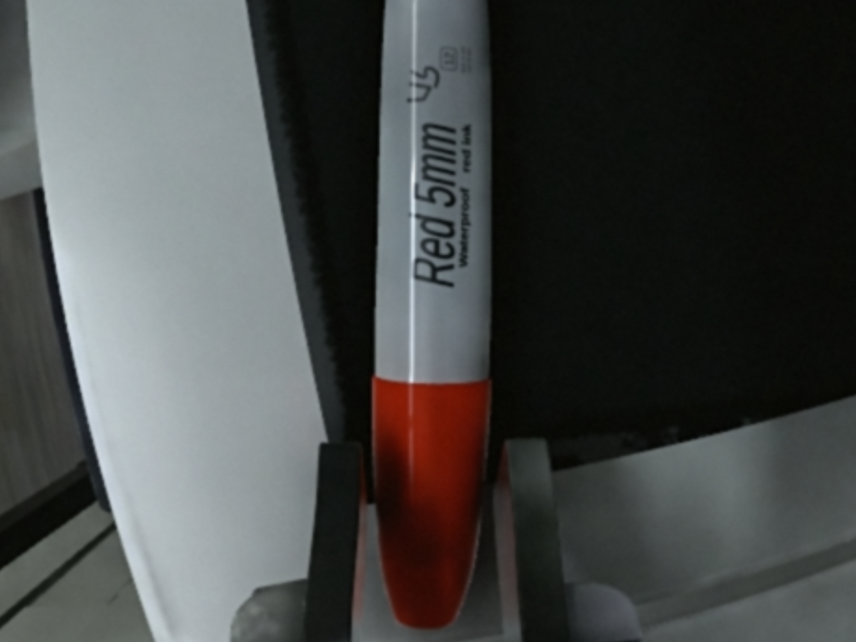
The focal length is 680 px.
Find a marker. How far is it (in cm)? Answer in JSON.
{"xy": [438, 54], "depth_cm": 11.4}
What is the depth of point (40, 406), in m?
1.178
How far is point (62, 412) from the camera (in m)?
1.178
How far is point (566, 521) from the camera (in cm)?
13.7
